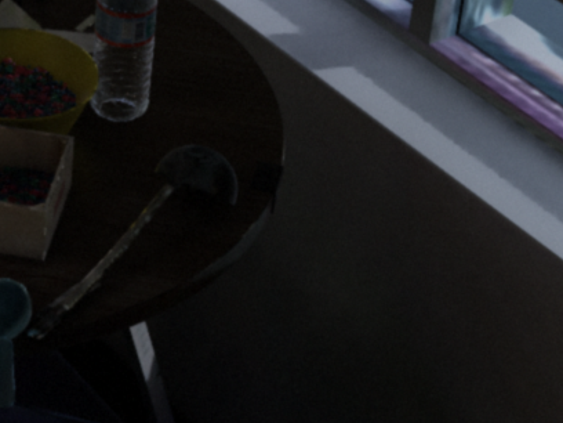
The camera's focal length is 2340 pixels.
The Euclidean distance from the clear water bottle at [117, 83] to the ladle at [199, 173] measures 0.19m.
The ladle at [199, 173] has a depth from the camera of 2.35m.
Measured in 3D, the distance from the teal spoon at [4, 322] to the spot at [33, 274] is 0.09m.
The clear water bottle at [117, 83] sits 2.48m from the camera.
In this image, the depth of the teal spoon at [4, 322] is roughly 2.22m.
